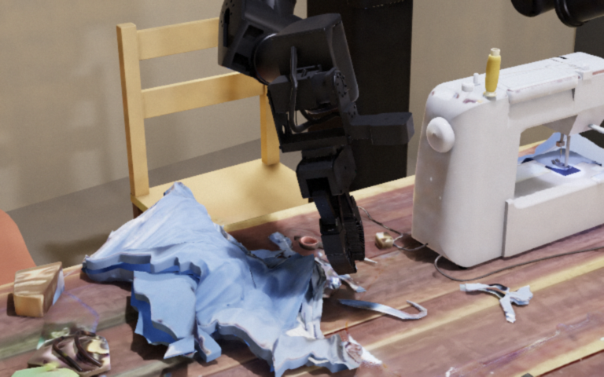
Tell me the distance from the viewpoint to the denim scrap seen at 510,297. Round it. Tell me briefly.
I'd estimate 1.5 m.

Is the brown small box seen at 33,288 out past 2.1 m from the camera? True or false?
false

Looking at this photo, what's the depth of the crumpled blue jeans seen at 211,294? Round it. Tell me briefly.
Its depth is about 1.4 m.

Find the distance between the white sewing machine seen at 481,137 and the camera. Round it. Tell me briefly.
1.5 m.

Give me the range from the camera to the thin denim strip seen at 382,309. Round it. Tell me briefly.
That's 1.4 m.

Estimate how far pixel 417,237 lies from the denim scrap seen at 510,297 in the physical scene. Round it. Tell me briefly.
That's roughly 0.2 m.

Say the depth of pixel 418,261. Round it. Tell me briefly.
1.6 m, roughly.

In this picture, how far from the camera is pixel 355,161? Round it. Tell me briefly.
It's about 2.1 m away.

